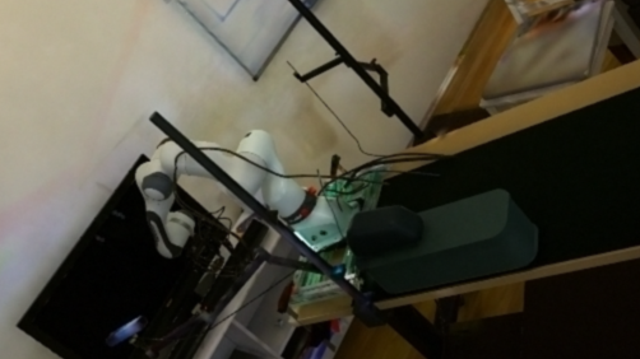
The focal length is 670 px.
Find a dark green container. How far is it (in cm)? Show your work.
Pixel: (454, 247)
Endpoints: (355, 266), (531, 222)
Apparent size = sqrt((531 - 355)^2 + (266 - 222)^2) = 181 px
Actual size: about 44.9 cm
Depth = focal length * actual size / apparent size = 670 * 44.9 / 181 = 166.2 cm
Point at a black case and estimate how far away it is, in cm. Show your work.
Pixel: (365, 234)
Endpoints: (347, 238), (421, 218)
Apparent size = sqrt((421 - 347)^2 + (238 - 218)^2) = 77 px
Actual size: about 19.4 cm
Depth = focal length * actual size / apparent size = 670 * 19.4 / 77 = 168.8 cm
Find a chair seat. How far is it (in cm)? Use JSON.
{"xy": [543, 46], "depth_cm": 252.7}
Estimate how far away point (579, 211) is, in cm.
150.6
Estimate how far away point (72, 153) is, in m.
2.670
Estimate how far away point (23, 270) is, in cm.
253.1
